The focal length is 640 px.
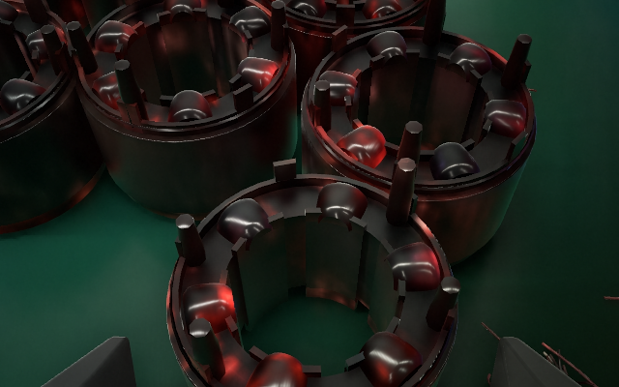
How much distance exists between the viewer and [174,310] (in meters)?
0.102

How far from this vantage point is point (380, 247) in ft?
0.366

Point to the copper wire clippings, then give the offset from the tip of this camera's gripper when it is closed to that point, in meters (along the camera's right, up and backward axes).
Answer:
[549,359], offset (0.049, -0.003, -0.015)

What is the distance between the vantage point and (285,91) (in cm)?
13.8

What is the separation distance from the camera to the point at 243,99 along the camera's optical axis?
0.420 feet

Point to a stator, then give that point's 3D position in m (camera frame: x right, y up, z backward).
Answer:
[351,238], at (0.008, -0.008, -0.117)

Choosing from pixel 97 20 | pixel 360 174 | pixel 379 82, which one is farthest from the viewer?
pixel 97 20

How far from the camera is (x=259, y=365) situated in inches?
3.81

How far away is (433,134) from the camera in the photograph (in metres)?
0.158

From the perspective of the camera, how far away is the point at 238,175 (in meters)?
0.142

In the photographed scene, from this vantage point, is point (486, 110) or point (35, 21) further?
point (35, 21)

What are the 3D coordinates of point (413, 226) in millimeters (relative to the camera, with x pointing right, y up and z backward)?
(19, -6, -115)

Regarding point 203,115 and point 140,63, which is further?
point 140,63

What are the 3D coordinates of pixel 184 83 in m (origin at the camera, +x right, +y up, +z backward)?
(-0.033, 0.029, -0.167)

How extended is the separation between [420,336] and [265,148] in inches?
2.29

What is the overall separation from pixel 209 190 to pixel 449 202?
53 mm

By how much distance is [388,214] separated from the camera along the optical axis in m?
0.114

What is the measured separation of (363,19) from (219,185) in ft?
0.171

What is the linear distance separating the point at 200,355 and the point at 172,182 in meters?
0.057
